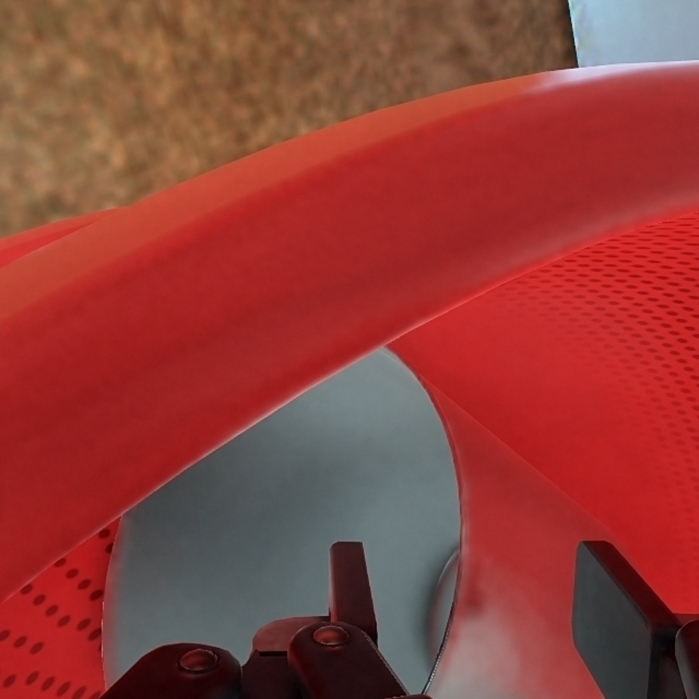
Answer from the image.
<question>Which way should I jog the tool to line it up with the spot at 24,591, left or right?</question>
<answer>left</answer>
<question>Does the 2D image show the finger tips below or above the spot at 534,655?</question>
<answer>Above.</answer>
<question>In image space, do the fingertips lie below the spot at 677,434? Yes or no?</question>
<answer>Yes.</answer>
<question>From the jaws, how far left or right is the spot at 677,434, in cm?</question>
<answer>8.0 right</answer>
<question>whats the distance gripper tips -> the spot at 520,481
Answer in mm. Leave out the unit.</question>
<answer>37</answer>
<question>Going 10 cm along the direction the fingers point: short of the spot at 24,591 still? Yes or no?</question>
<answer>No.</answer>
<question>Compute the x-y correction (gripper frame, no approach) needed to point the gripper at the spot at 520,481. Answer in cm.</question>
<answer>1.8 right, 1.1 up</answer>
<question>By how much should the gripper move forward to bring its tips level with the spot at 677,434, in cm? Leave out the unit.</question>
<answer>8.8</answer>
